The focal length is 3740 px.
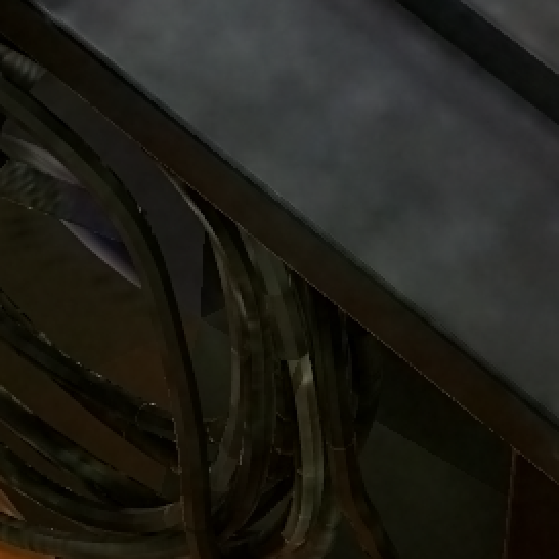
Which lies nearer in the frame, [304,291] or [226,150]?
[226,150]

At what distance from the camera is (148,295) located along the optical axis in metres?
0.684

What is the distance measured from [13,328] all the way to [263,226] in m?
0.195

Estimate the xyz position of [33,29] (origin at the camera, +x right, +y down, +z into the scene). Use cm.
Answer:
(-4.1, -4.1, 62.0)

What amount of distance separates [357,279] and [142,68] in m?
0.053

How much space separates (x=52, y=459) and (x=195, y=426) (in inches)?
3.78

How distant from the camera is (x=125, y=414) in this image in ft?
2.545

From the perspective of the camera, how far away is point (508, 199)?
591 millimetres

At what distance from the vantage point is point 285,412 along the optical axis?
2.309 ft

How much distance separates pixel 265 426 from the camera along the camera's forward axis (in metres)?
0.688

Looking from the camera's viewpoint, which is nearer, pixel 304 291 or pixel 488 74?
pixel 488 74

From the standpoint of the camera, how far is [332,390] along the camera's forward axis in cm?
68.0

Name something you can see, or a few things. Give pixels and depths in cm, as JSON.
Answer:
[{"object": "dark curved cable", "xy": [62, 148], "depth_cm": 66.3}]

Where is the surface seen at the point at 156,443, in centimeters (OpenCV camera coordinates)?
(-2.5, 3.4, 77.8)

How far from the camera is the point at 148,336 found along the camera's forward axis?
1502 mm

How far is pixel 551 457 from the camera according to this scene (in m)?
0.572

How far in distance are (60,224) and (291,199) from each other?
3.117 ft
